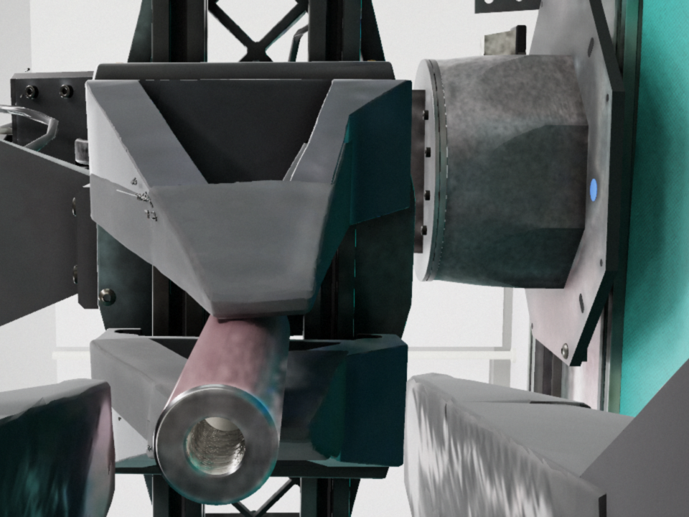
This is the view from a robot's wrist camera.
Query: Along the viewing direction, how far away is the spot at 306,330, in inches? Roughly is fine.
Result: Roughly 8 in.
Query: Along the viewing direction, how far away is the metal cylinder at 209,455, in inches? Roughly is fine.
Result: Roughly 4 in.
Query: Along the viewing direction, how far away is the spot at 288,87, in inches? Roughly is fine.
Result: Roughly 8 in.
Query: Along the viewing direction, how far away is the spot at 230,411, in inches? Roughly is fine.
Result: Roughly 4 in.
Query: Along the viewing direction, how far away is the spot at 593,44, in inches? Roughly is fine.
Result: Roughly 21 in.
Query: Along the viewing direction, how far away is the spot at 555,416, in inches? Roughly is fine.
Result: Roughly 3 in.
